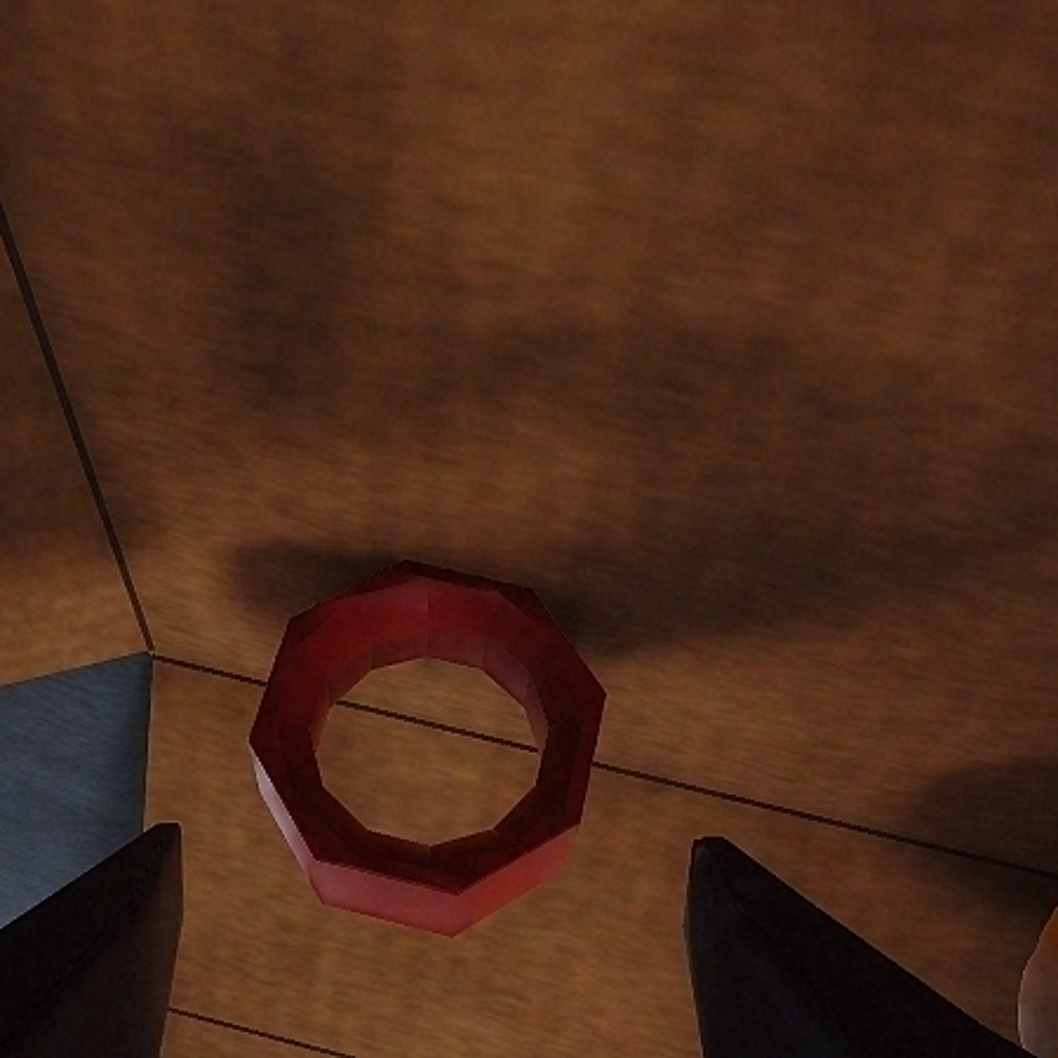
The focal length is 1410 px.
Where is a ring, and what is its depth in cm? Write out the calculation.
Location: (452, 603)
Edges: (378, 918), (467, 574)
Size in pixels = sqrt((467 - 378)^2 + (918 - 574)^2) = 355 px
Physical size ≈ 3.4 cm
Distance = focal length * physical size / size in pixels = 1410 * 3.4 / 355 = 13.5 cm
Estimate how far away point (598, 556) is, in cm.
13.4
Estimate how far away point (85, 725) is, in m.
0.222
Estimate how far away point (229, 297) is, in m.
0.114
